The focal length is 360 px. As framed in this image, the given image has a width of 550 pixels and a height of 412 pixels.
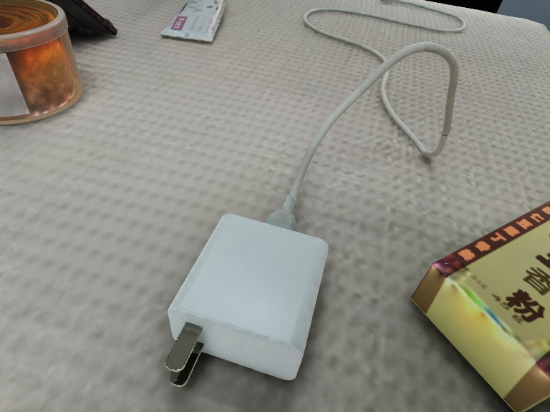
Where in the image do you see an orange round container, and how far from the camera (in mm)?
(23, 85), 225 mm

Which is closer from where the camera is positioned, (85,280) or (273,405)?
(273,405)

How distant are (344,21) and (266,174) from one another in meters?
0.361

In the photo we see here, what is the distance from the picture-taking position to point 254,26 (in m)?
0.434

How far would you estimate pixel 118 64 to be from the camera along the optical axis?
321mm

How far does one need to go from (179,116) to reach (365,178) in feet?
0.467

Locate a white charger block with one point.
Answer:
[220, 308]

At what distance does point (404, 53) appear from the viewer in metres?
0.174

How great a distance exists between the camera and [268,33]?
419 mm

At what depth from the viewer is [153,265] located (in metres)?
0.168

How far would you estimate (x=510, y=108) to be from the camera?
33.6 centimetres

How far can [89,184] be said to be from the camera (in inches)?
8.03

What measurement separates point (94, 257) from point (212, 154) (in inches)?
3.89

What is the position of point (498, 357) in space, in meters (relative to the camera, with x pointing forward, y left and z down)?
(0.135, -0.084, 0.057)

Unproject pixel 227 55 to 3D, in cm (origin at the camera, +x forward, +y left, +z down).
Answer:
(36.0, 4.8, -15.1)

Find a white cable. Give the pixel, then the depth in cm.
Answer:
(305, 165), 19.2 cm

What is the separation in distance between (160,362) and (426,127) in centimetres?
25.9

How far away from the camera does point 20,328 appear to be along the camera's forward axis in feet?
0.461

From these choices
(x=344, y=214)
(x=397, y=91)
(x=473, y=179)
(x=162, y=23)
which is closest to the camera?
(x=344, y=214)

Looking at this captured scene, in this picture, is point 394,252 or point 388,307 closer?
point 388,307
